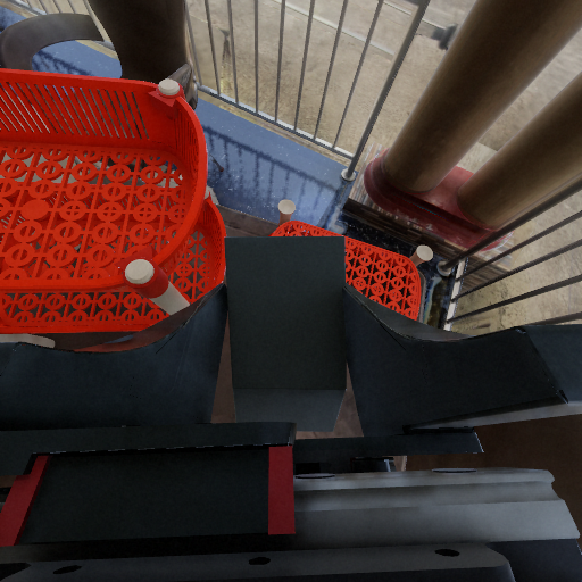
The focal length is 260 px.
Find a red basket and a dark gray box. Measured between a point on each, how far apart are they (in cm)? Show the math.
Red basket: at (409, 265), depth ≈ 47.7 cm
Dark gray box: at (309, 363), depth ≈ 13.2 cm
Offset across the image ≈ 22.7 cm
Depth offset = 47.7 - 13.2 = 34.5 cm
Distance = √(offset across the image² + depth offset²) = √(22.7² + 34.5²) = 41.3 cm
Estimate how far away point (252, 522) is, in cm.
2.7
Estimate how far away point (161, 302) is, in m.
0.211
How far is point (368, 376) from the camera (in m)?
0.102
